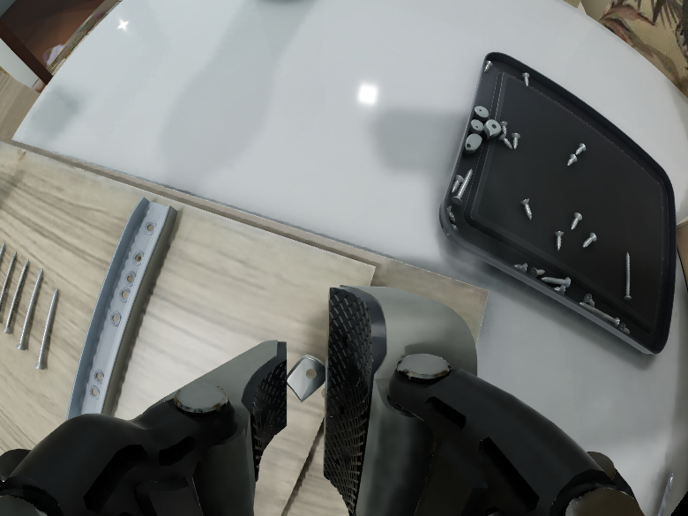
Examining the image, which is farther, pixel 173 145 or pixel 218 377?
pixel 173 145

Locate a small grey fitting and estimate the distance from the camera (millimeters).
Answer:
(300, 378), 90 millimeters

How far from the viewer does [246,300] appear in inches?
5.11

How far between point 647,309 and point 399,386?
0.832 feet

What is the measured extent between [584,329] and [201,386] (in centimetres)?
21.9

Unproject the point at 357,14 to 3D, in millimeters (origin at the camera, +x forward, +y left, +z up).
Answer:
(211, -18, 200)

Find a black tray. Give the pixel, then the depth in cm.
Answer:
(489, 229), 16.8 cm

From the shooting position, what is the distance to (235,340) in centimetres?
12.6

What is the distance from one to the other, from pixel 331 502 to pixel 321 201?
15.9cm

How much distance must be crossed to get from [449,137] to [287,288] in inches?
5.47

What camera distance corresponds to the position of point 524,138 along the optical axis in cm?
18.2

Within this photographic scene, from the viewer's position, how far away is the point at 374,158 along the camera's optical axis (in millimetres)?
181

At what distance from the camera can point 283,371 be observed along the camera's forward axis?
0.072 metres

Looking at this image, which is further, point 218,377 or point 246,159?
point 246,159

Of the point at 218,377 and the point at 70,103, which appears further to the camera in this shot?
the point at 70,103

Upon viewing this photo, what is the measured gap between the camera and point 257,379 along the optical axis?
63mm

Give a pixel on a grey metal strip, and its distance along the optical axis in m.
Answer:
(102,339), 0.118 m

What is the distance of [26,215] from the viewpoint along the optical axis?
12.5cm

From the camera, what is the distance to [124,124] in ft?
0.589

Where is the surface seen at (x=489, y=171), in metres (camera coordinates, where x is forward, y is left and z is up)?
(0.175, -0.089, 0.050)
